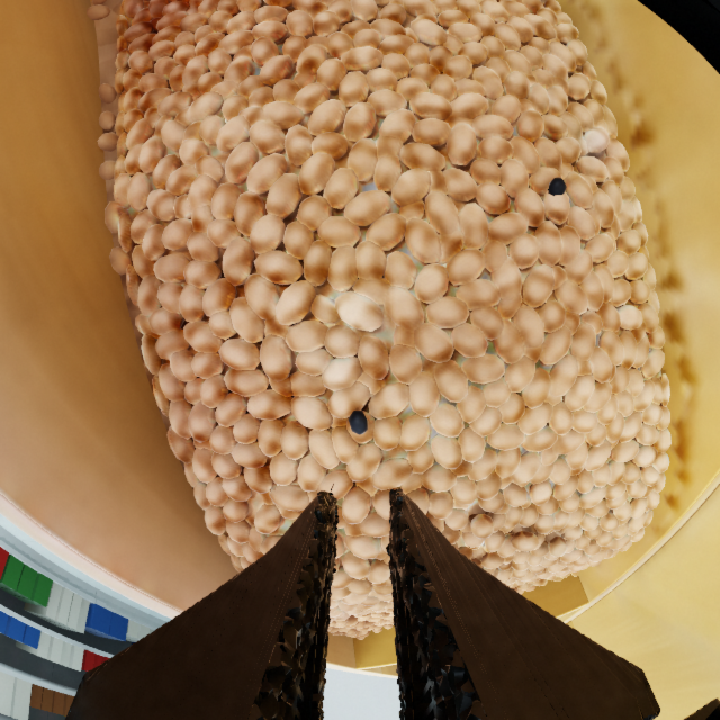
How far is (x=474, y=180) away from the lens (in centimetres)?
12.0

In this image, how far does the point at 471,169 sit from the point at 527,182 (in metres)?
0.021

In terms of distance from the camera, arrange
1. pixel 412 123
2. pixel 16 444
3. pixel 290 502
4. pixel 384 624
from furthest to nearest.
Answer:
pixel 384 624 > pixel 290 502 > pixel 412 123 > pixel 16 444

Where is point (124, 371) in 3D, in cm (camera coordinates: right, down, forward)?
(-9.2, 0.5, 12.3)

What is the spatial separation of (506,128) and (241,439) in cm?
15.5

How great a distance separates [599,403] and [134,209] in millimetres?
211

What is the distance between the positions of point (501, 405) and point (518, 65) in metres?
0.145

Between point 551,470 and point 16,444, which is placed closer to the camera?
point 16,444

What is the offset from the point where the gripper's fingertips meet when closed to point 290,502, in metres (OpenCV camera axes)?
(-0.028, 0.016, 0.043)

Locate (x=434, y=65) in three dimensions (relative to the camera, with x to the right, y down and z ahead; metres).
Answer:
(0.030, -0.118, 0.112)

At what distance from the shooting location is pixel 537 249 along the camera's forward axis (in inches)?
4.64

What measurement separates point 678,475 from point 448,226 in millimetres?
174

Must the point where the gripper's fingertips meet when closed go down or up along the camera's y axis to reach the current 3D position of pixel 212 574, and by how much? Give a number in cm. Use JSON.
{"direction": "down", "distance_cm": 5.5}

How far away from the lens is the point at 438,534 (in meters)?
0.065

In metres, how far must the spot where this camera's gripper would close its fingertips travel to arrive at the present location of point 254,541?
0.081

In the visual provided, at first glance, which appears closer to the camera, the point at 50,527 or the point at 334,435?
the point at 50,527

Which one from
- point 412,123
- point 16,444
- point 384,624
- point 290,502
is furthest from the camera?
point 384,624

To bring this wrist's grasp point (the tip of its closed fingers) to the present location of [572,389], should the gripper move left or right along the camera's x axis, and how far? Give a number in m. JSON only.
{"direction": "right", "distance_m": 0.084}

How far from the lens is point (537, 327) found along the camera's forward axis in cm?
12.2

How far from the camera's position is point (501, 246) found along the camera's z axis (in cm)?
12.0

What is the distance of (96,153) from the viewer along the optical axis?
0.117 m

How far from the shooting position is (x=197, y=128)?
11.6 cm

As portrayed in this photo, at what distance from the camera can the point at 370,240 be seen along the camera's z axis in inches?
4.66

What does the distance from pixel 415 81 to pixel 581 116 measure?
0.251 ft

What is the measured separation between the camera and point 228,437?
133 millimetres

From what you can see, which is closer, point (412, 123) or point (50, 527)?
point (50, 527)

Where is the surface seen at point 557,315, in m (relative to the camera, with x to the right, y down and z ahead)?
(0.073, -0.016, 0.122)
